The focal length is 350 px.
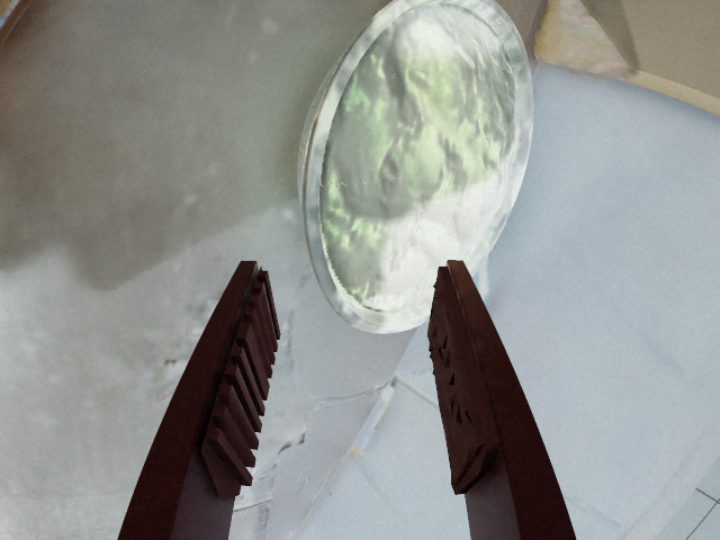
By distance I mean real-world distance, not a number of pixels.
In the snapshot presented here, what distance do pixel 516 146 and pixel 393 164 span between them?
0.113 meters

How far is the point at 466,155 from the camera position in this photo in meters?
0.138

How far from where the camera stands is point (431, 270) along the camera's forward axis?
6.29 inches

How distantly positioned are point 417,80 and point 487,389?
0.101 metres

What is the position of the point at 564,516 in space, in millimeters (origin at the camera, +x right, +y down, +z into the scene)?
(25, 31, 31)

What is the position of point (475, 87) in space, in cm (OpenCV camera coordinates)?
(4.6, -7.3, 12.4)

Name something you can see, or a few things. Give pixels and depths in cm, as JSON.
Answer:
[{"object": "flour bowl", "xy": [311, 221], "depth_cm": 10.1}]

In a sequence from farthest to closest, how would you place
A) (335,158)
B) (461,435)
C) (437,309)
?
(335,158) > (437,309) > (461,435)

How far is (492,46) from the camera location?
12.9 cm

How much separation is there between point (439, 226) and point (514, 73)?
0.322ft

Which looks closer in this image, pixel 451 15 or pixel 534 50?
pixel 451 15

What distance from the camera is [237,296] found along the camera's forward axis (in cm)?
6.6

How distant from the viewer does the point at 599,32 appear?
0.181m

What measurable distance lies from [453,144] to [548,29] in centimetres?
19.6

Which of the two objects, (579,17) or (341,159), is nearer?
(341,159)

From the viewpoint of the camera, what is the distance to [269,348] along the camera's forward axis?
7.5 centimetres

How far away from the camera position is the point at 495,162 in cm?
15.5

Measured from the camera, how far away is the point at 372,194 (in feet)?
0.389
